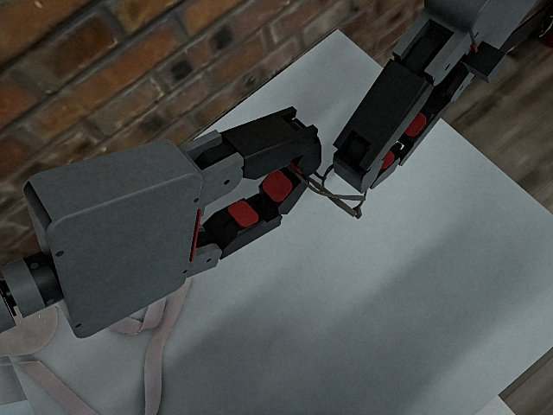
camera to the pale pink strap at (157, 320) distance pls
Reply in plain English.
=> The pale pink strap at (157, 320) sits 0.603m from the camera.
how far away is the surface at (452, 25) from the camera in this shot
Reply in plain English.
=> In this image, the depth of the surface at (452, 25) is roughly 0.305m.
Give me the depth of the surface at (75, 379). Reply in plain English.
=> The distance from the camera to the surface at (75, 379) is 0.604m.
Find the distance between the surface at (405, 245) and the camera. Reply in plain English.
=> By my estimate, the surface at (405, 245) is 0.587m from the camera.
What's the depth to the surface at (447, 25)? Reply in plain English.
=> By my estimate, the surface at (447, 25) is 0.307m from the camera.
